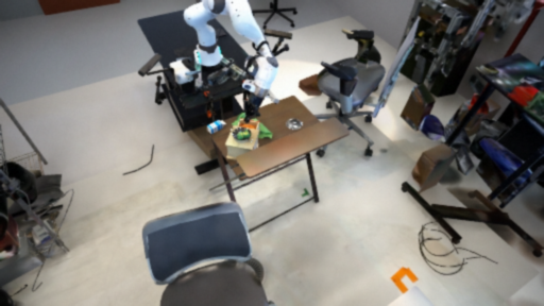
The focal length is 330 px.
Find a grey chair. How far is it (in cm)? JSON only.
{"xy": [236, 281], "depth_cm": 164.0}
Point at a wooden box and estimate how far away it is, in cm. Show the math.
Pixel: (235, 150)
Opposite edges: (227, 138), (258, 140)
Size in pixels = √((258 − 227)² + (140 − 138)²) = 31 px
Real size ≈ 16.3 cm
Depth = focal length × real size ÷ size in pixels = 330 × 16.3 ÷ 31 = 173.5 cm
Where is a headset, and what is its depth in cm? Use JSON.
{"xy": [186, 74], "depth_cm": 200.4}
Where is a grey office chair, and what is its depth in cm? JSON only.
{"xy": [363, 77], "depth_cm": 264.8}
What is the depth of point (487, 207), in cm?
249.6
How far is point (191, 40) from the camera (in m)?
2.517
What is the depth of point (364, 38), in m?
2.528
